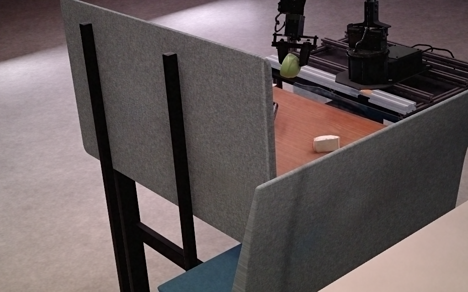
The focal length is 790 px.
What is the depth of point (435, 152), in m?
1.527
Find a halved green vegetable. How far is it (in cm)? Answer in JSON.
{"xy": [289, 64], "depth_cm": 163.7}
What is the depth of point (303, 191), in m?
1.256
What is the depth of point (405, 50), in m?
1.972
